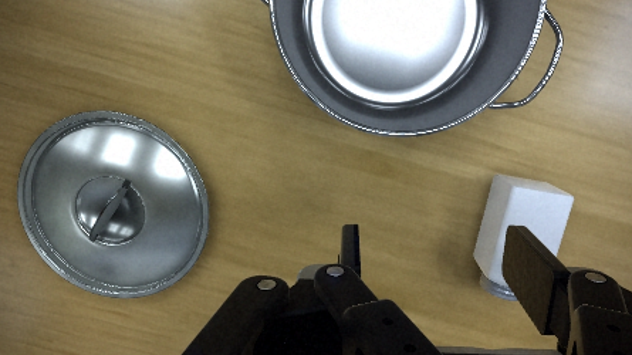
further back: the spot at pixel (x=519, y=227) or the spot at pixel (x=544, y=274): the spot at pixel (x=519, y=227)
distance from camera to the silver metal pot at (x=395, y=39): 24 centimeters
distance camera to the spot at pixel (x=323, y=44): 24 centimeters
the silver pot lid at (x=135, y=181) range from camera: 26 centimeters
the spot at pixel (x=206, y=17) camera distance: 25 centimeters
